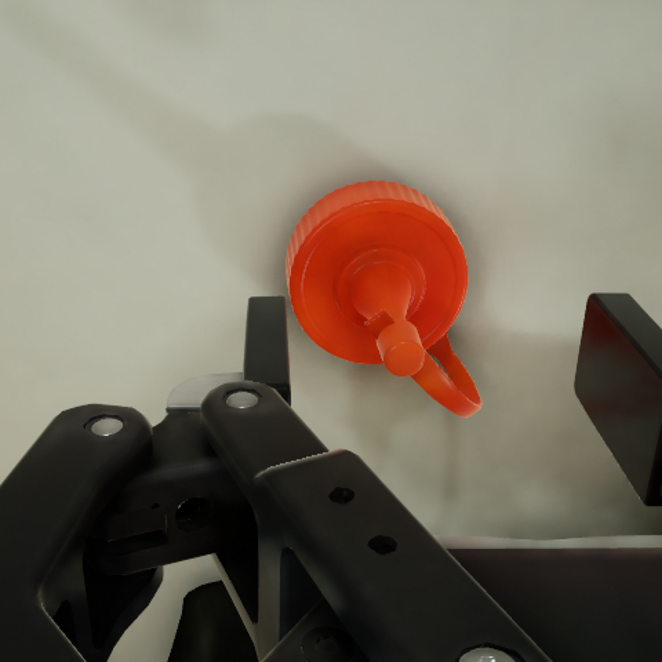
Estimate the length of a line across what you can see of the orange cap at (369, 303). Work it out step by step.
Real size ≈ 4.0 cm
Edges: (293, 312), (465, 293)
Apparent size = √((465 - 293)² + (312 - 293)²) = 173 px
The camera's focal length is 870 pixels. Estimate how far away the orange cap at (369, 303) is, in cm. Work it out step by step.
Distance from the camera = focal length × real size / apparent size = 870 × 4.0 / 173 = 20.1 cm
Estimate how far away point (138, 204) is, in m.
0.208
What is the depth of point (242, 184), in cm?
20.6
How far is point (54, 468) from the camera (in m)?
0.107
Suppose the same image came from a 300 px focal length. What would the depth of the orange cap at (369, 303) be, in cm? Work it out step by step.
Distance from the camera = focal length × real size / apparent size = 300 × 4.0 / 173 = 6.9 cm
